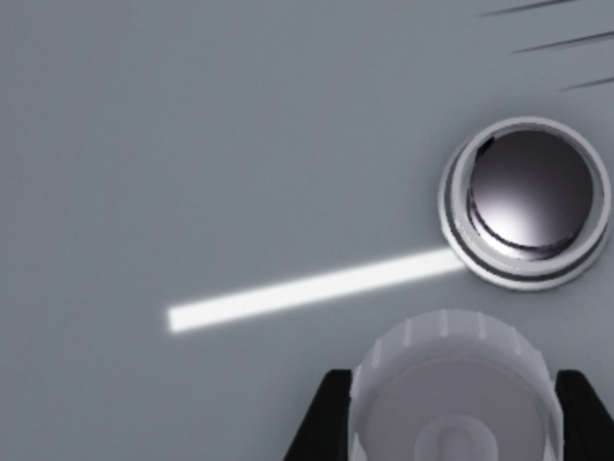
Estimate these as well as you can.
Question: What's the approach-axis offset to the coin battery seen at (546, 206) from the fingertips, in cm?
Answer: 2.6 cm.

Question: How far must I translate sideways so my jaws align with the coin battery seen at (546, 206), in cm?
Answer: Right 1.5 cm.

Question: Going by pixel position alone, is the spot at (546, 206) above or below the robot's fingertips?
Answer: Above.

